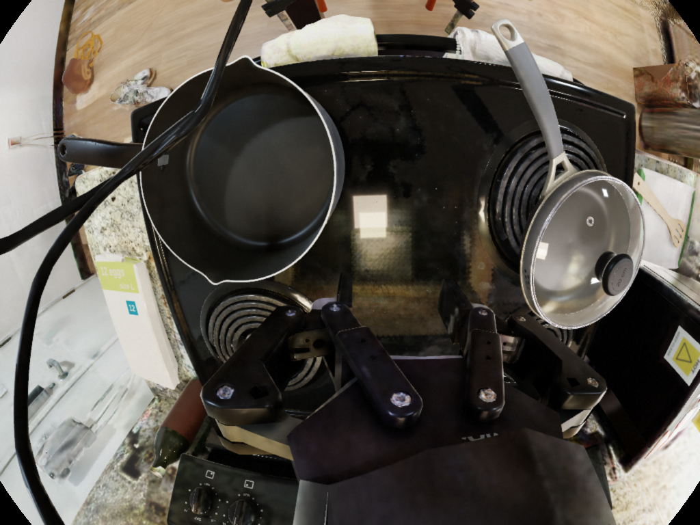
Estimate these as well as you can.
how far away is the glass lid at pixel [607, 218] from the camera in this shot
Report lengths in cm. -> 22.3
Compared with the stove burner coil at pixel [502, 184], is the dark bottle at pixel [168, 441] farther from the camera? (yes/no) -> yes
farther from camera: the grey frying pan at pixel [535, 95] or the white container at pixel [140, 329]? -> white container
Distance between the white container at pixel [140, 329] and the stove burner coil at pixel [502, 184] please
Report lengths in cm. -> 64.0
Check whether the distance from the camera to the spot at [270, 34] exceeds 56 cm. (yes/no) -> yes
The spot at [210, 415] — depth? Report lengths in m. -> 0.068
